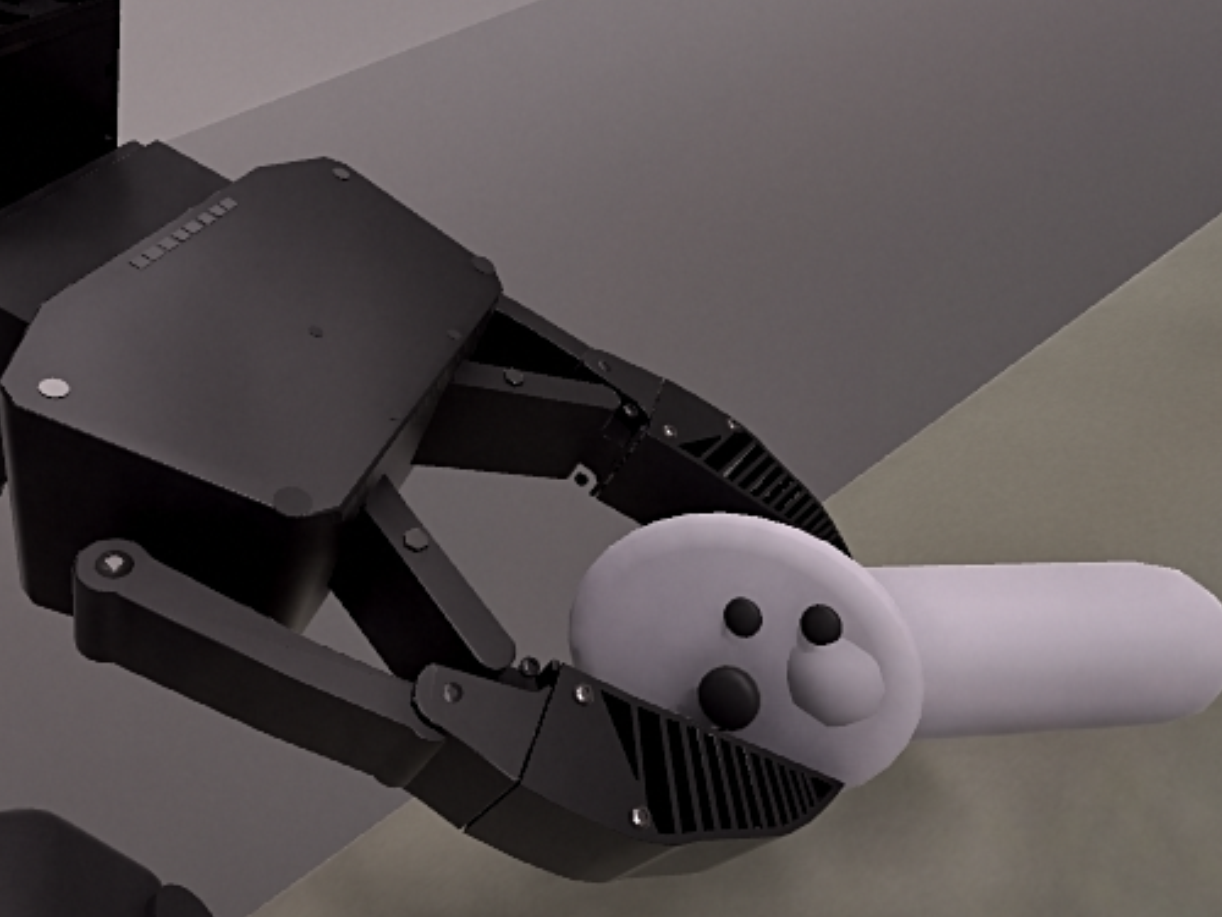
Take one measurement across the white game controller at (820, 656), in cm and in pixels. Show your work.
Physical size: about 13.1 cm
Endpoints: (569, 626), (1211, 703)
Size in the image = sqrt((1211 - 569)^2 + (703 - 626)^2) = 647 px
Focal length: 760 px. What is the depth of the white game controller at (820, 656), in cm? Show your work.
Distance = focal length * physical size / size in the image = 760 * 13.1 / 647 = 15.4 cm
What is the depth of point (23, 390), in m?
0.10
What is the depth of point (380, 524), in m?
0.12
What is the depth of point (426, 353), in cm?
13.4
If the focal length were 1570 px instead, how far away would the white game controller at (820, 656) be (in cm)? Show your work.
Distance = focal length * physical size / size in the image = 1570 * 13.1 / 647 = 31.8 cm
